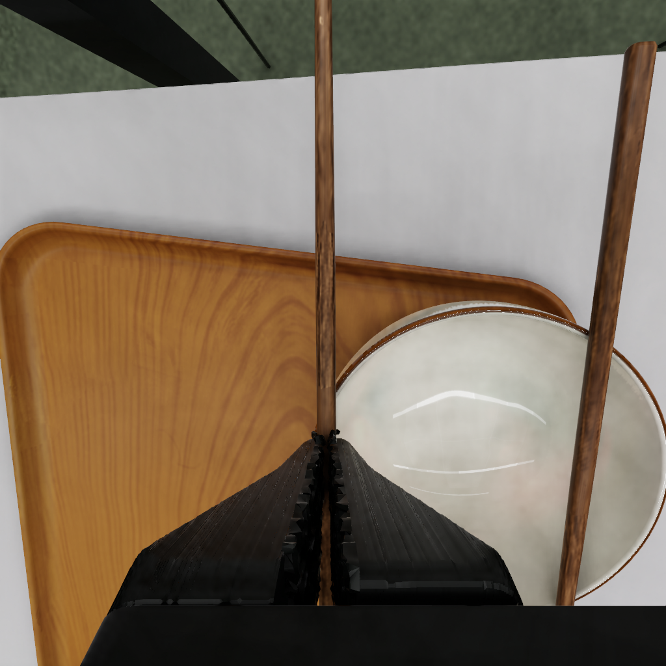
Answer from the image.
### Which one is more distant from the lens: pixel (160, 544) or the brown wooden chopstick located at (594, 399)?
brown wooden chopstick located at (594, 399)

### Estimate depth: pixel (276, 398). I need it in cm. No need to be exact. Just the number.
22

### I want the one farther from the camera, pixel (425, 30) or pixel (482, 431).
pixel (425, 30)

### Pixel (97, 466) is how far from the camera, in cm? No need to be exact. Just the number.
24

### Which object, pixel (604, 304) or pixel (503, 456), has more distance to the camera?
pixel (503, 456)

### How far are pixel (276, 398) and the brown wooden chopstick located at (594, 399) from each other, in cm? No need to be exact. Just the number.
14

